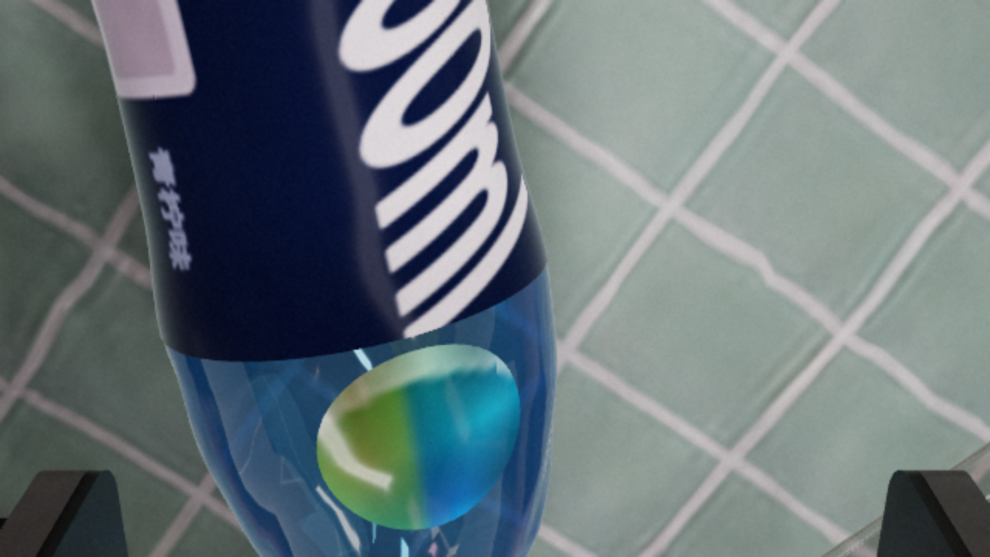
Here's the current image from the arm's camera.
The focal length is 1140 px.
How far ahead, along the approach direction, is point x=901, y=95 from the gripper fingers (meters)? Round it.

0.12 meters

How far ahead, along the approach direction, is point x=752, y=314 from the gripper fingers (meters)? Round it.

0.12 meters

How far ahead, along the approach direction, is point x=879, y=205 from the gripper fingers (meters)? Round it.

0.12 meters

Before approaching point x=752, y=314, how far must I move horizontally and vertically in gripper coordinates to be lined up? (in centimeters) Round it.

Right 6 centimeters / down 3 centimeters

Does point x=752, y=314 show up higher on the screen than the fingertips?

Yes

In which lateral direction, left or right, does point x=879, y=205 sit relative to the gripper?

Right

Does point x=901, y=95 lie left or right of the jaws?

Right

